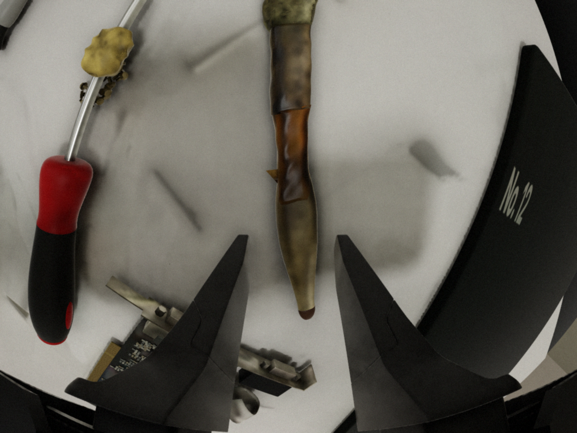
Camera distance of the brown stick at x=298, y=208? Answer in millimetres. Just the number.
112
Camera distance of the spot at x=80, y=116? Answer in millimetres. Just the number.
80
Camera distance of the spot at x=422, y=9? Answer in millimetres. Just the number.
97
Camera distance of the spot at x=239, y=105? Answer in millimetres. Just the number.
103
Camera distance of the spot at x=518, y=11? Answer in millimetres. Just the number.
99
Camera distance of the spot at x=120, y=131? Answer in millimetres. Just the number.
97
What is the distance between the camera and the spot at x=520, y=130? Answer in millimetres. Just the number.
115
